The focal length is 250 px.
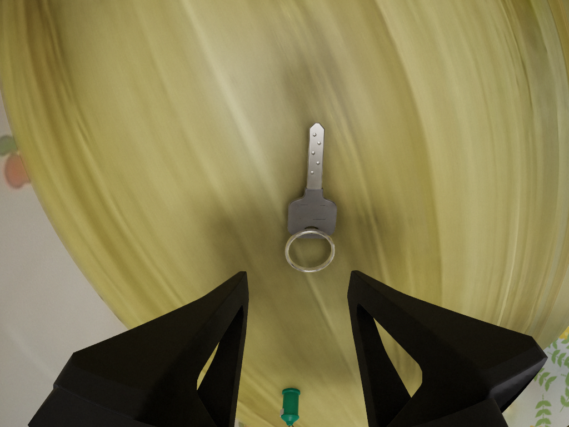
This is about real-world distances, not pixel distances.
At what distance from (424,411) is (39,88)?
25.1cm

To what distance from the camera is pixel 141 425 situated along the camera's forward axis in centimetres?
2.0

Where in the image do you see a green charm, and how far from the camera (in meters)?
(292, 414), 0.182 meters

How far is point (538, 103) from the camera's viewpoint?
98 millimetres

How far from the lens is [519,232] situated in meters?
0.138

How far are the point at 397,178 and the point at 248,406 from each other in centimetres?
29.1

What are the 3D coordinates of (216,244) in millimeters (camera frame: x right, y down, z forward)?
(-40, 19, 145)

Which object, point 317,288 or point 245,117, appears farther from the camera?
point 317,288

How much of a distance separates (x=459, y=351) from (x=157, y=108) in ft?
0.491

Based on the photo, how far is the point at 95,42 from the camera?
94 millimetres

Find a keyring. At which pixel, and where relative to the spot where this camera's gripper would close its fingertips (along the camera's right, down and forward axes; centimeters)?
[301, 208], offset (0.3, -3.2, 2.9)

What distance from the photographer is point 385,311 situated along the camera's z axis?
0.208 feet

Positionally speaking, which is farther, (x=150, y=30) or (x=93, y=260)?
(x=93, y=260)

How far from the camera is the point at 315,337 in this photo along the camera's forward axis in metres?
0.176

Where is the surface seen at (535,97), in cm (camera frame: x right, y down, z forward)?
(17.3, -8.0, 9.7)

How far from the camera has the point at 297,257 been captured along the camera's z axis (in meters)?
0.147

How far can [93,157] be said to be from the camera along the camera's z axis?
0.123 m

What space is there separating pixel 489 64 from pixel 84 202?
27.5 cm

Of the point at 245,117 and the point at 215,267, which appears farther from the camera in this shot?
the point at 215,267
